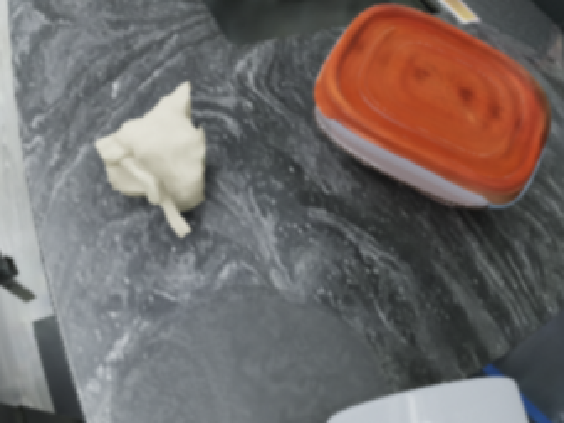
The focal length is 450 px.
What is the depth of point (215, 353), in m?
0.239
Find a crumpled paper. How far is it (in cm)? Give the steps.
Location: (151, 143)
Opposite edges: (139, 117), (197, 204)
Apparent size = sqrt((197 - 139)^2 + (204 - 117)^2) = 105 px
Physical size ≈ 6.6 cm
Depth = focal length * physical size / apparent size = 450 * 6.6 / 105 = 28.3 cm
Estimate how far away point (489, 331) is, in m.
0.246
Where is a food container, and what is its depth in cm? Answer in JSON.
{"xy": [460, 198], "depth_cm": 23.9}
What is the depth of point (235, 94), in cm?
32.5
